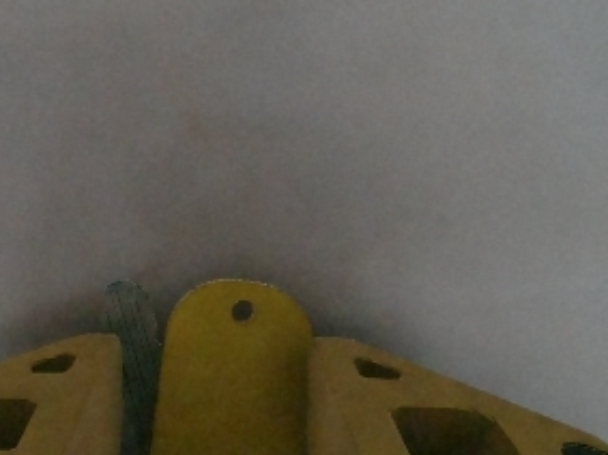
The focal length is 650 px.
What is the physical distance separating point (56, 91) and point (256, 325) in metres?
0.046

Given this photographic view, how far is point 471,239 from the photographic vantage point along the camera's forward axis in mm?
104

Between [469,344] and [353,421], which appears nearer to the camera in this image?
[353,421]

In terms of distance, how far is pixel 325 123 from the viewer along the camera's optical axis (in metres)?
0.100

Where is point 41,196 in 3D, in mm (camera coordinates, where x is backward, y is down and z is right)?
(-95, -5, -40)

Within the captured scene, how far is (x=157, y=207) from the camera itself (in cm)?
9.7

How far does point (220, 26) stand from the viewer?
0.096m

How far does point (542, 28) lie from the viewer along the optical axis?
0.103 metres

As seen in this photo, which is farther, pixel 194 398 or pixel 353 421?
pixel 194 398

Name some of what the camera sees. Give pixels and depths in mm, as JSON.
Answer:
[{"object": "yellow key tag", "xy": [215, 445], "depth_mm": 95}]

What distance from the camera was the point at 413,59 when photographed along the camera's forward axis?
0.331ft

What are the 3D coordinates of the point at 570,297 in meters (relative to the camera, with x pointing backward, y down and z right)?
(-0.107, 0.009, 0.038)

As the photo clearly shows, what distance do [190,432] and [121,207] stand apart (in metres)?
0.034

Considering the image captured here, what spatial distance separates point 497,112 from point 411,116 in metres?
0.013

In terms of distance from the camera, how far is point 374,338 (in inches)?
4.07

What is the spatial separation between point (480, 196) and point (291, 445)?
0.046m

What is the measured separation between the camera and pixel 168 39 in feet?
0.313
